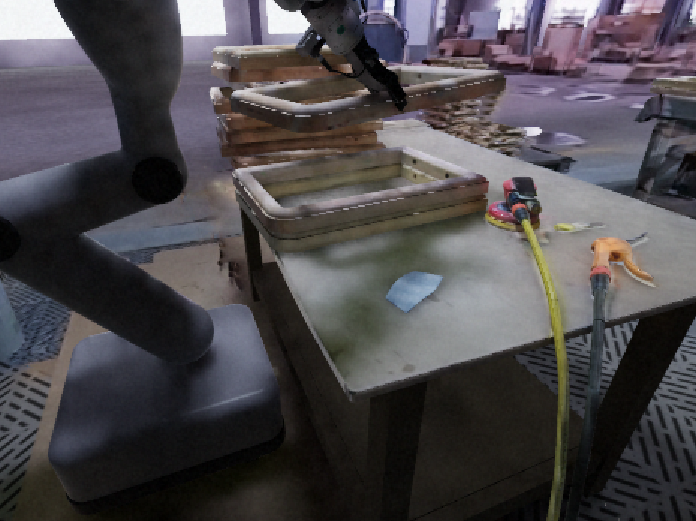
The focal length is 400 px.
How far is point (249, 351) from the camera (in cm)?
121.3
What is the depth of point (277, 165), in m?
0.951
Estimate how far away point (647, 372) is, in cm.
86.3
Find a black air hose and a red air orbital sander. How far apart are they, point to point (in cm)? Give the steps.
Black air hose: pixel (574, 505), depth ~ 49.5 cm
Red air orbital sander: pixel (514, 207), depth ~ 72.4 cm
Difference across the image ~ 39.7 cm
Depth difference = 72.4 - 49.5 = 22.9 cm
Distance = sqrt(difference across the image**2 + depth difference**2) = sqrt(39.7**2 + 22.9**2) = 45.8 cm
